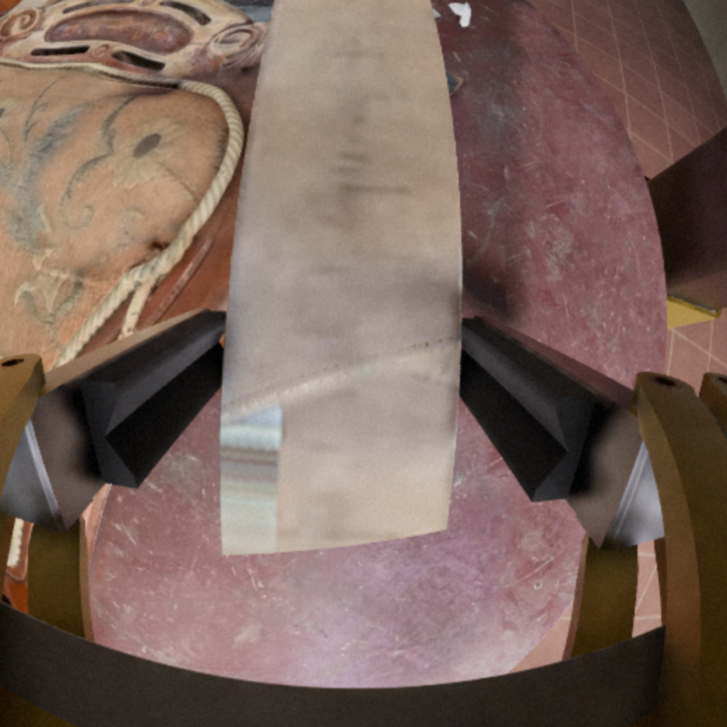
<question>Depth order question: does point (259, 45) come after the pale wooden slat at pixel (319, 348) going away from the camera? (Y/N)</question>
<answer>Y.</answer>
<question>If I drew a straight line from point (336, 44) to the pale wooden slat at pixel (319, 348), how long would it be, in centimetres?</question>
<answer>11.7</answer>
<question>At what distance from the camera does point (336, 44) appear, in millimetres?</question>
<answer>112</answer>
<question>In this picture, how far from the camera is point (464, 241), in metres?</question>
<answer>0.275</answer>
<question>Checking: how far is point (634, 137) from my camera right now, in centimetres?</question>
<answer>123.3</answer>
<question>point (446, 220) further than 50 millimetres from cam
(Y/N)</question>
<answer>Y.</answer>
